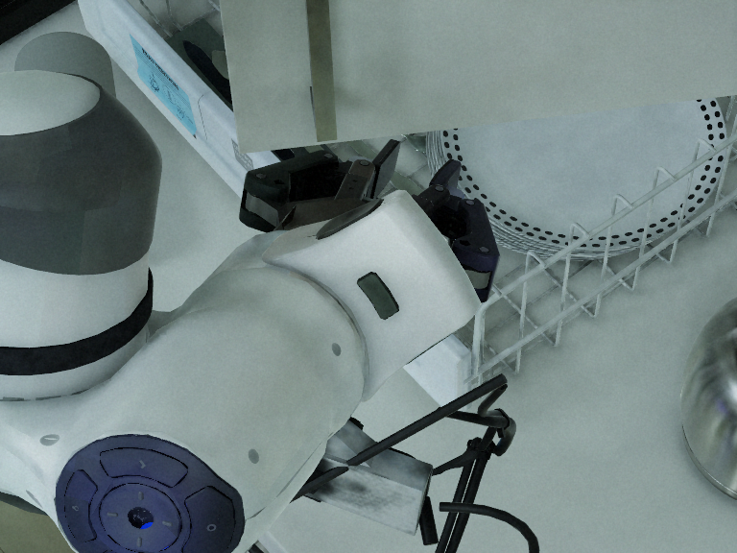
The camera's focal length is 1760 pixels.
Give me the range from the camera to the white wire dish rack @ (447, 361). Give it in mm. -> 1380 mm
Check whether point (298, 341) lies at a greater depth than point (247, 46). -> Nope
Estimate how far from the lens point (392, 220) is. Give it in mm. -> 746 mm
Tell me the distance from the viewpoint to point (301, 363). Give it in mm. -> 708 mm
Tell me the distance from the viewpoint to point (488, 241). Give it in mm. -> 874 mm
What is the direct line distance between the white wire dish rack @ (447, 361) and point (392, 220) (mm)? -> 642 mm
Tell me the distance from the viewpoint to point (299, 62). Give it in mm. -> 999 mm
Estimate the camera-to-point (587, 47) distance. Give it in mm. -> 1022 mm
